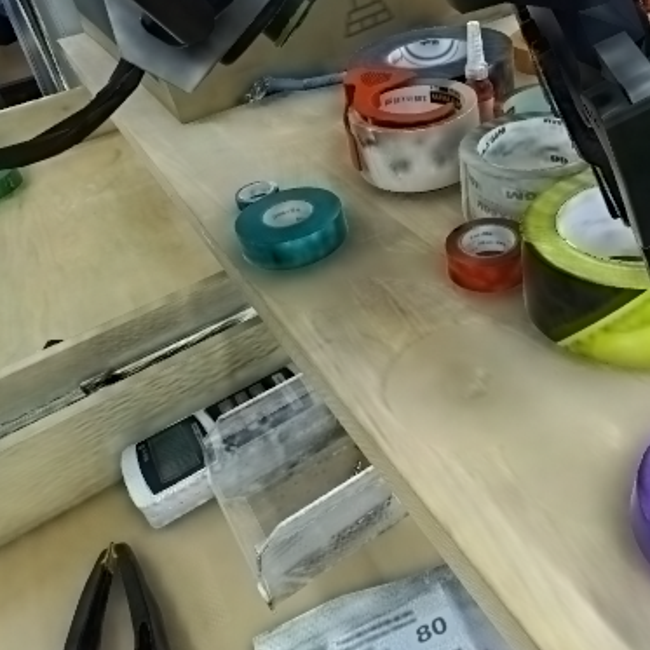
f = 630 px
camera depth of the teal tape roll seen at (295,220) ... 0.45m
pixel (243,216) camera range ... 0.44m
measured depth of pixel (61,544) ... 0.49m
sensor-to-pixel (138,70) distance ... 0.24m
